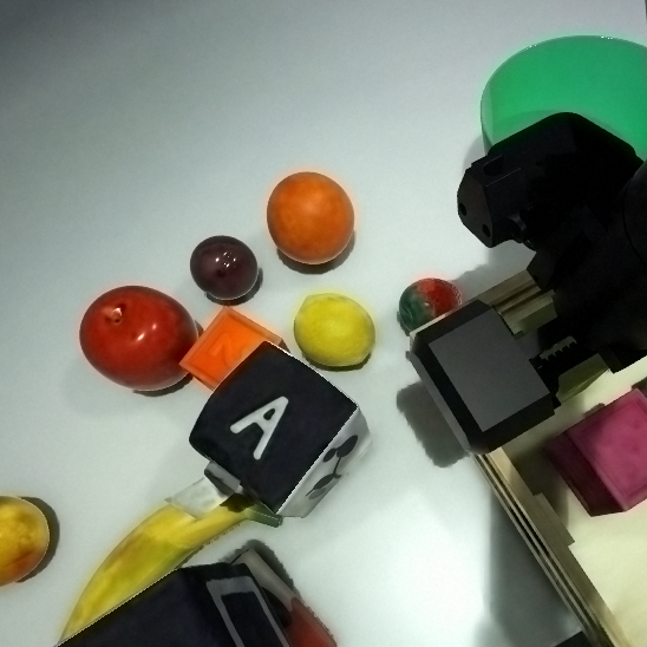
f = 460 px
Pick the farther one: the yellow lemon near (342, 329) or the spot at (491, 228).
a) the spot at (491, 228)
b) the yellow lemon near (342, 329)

b

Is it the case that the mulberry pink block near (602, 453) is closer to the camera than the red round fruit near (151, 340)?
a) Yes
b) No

a

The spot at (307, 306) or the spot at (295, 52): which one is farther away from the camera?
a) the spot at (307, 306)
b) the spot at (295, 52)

b

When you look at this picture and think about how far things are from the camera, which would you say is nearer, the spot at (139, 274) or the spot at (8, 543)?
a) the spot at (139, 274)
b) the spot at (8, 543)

b

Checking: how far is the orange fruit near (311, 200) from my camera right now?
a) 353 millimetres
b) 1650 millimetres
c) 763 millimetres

a

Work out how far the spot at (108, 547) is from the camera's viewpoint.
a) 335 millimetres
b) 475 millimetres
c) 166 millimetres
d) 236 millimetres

a

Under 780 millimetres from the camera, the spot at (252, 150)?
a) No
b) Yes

b

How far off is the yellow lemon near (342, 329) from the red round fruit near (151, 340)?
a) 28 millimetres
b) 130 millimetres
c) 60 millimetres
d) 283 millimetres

b

